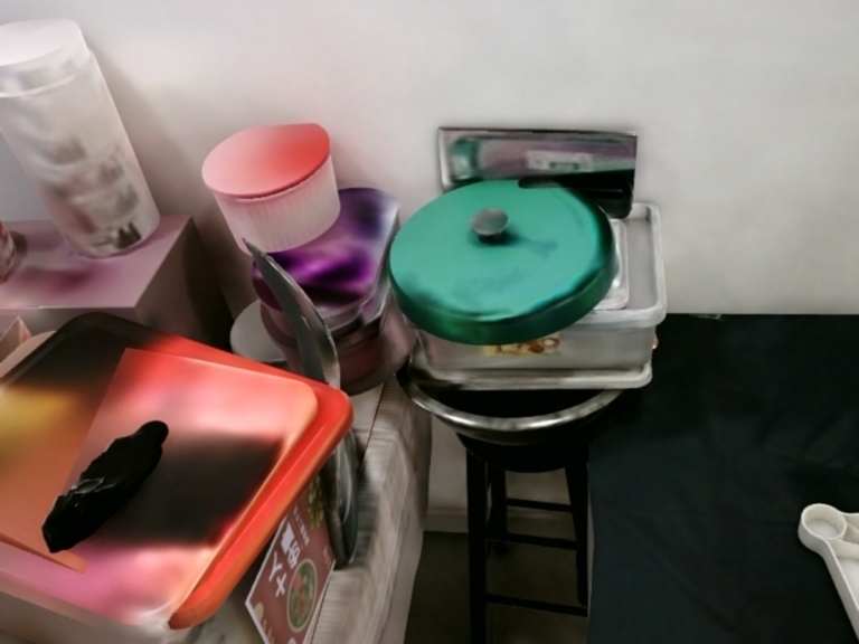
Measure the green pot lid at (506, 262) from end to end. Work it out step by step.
True size ≈ 36.3 cm
Edges: (386, 262), (617, 262)
Size in the image = 617 − 386 = 231 px
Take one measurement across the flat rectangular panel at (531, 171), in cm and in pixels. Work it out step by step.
True size ≈ 33.3 cm
Edges: (440, 169), (635, 175)
Size in the image = √((635 − 440)² + (175 − 169)²) = 195 px
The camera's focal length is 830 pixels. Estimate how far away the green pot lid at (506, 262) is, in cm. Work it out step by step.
Distance from the camera = focal length × true size ÷ size in the image = 830 × 36.3 ÷ 231 = 130.4 cm
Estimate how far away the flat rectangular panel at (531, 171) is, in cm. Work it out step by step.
Distance from the camera = focal length × true size ÷ size in the image = 830 × 33.3 ÷ 195 = 141.7 cm
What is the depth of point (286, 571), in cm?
112.2
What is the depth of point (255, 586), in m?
1.036
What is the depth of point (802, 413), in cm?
139.7
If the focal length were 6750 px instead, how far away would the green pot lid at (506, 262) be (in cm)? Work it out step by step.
Distance from the camera = focal length × true size ÷ size in the image = 6750 × 36.3 ÷ 231 = 1060.7 cm
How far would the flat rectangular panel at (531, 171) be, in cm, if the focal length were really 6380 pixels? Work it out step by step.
Distance from the camera = focal length × true size ÷ size in the image = 6380 × 33.3 ÷ 195 = 1089.5 cm
